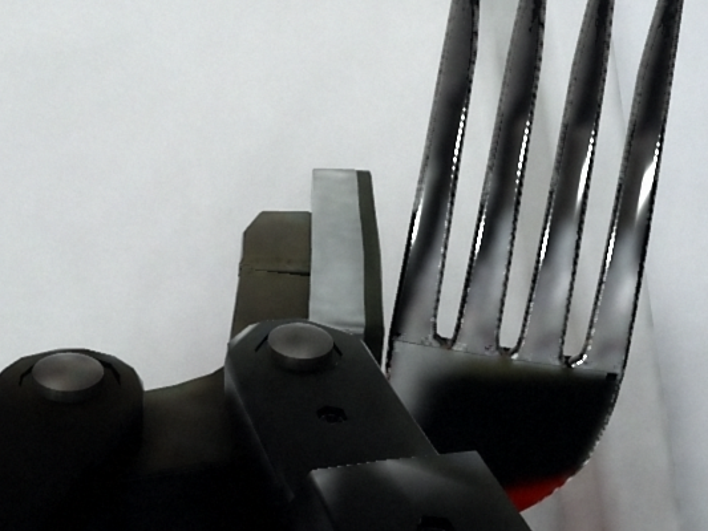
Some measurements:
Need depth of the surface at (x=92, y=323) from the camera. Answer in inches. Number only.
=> 10.4
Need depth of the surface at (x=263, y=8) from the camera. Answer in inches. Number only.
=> 10.5
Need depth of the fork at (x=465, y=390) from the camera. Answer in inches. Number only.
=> 6.3
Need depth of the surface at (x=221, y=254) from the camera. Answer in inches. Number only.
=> 10.5
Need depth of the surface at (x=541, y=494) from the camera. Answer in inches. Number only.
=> 6.7
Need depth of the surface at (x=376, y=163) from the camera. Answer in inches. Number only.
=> 10.5
